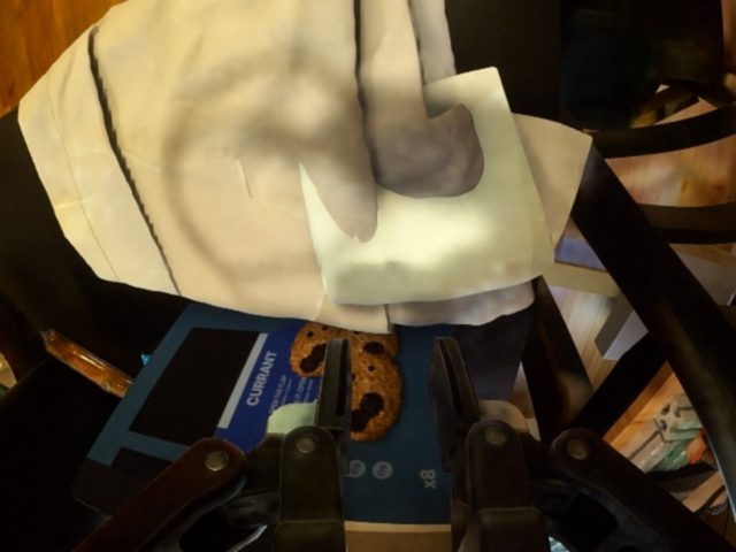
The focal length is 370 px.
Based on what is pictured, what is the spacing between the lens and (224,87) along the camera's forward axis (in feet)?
0.501

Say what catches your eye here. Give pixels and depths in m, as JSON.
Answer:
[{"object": "shiny wrapped snack", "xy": [71, 354], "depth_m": 0.310}, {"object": "napkin", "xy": [508, 238], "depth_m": 0.165}]

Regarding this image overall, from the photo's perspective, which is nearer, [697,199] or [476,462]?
[476,462]

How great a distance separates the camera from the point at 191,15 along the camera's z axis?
134mm

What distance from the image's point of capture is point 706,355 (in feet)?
0.402

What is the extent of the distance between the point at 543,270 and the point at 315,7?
6.33 inches

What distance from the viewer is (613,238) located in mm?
215

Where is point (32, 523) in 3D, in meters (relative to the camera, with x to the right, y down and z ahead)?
(-0.304, 0.225, 0.179)

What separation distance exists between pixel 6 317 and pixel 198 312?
12.83 inches

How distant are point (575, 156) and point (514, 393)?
4.802ft

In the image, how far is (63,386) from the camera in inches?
12.07

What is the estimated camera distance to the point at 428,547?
0.116 meters

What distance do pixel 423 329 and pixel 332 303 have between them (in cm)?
6.0

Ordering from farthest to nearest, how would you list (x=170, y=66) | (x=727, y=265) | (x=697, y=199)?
(x=697, y=199) → (x=727, y=265) → (x=170, y=66)

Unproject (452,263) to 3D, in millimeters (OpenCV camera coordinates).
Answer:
(41, -6, 175)

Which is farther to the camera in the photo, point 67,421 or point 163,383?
point 67,421

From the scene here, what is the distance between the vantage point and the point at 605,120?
16.39 inches

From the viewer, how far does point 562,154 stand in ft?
0.547
